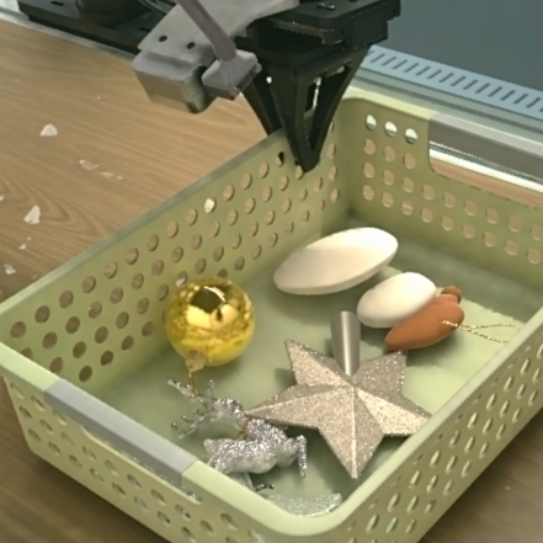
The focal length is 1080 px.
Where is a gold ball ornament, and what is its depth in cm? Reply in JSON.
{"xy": [198, 324], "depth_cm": 56.0}
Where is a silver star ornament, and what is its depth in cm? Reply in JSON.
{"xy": [357, 395], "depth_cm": 54.1}
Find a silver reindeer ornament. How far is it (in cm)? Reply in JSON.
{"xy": [272, 447], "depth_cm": 52.1}
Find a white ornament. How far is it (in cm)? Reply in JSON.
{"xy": [411, 317], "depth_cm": 59.1}
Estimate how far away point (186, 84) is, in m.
0.535
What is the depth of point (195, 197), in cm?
57.7
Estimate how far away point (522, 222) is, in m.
0.614
